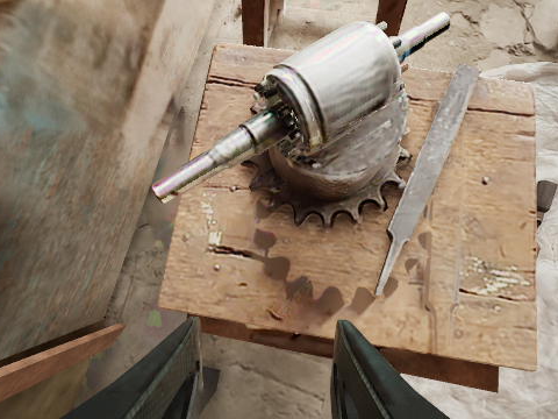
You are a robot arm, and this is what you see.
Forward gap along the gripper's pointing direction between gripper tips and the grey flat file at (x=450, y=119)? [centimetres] ~21 cm
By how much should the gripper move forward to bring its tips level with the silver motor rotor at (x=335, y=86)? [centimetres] ~10 cm
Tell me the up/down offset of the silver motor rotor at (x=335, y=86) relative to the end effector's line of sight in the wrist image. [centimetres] Up 7 cm
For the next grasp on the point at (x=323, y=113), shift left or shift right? Right
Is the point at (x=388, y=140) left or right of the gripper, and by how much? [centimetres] Right 8 cm
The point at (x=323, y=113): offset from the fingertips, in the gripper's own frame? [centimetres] Right 3 cm / up 6 cm / forward 9 cm
